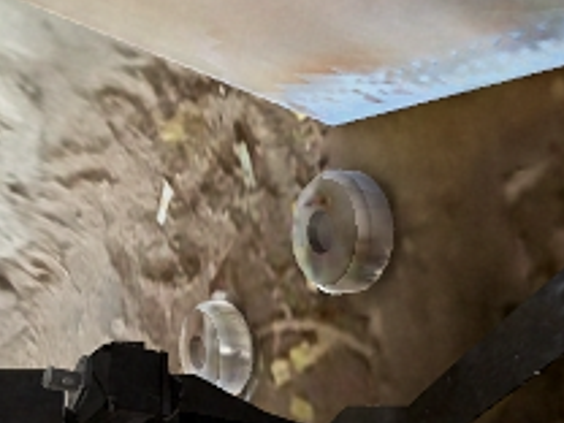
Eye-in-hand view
Input: Is the spot at pixel <313, 231> less than 360 millimetres from the camera?
Output: No
Input: Is the round translucent disc seen at <345, 234> less than 200 millimetres from the camera?
Output: No
Input: Is the spot at pixel <429, 421> less than 200 millimetres from the camera?
Output: No
Input: Is the spot at pixel <134, 351> less than 140 millimetres from the camera?
Output: No
Input: Is the spot at pixel <237, 386> less than 1000 millimetres from the camera?
Output: Yes
